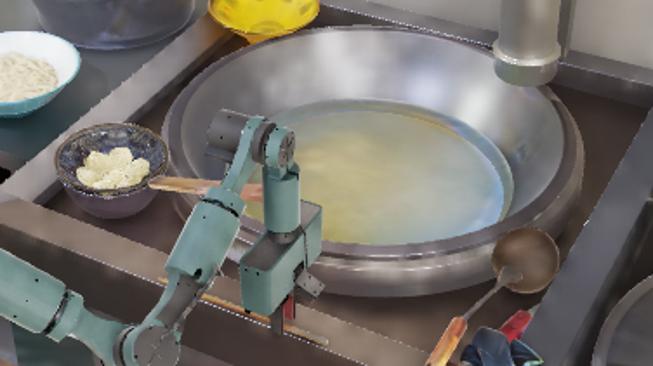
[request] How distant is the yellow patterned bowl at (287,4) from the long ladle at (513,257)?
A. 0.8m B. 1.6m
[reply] A
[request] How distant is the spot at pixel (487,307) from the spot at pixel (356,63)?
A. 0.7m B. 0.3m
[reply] A
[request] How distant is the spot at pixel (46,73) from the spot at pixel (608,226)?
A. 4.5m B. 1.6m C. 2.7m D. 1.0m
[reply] D
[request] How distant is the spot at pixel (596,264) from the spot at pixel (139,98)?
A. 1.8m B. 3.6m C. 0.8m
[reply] C
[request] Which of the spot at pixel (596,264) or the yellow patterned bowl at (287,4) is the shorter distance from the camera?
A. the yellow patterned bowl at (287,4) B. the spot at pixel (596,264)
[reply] B
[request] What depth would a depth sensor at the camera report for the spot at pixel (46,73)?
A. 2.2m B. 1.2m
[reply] A
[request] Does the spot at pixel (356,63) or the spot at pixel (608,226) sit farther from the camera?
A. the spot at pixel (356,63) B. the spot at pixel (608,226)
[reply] A
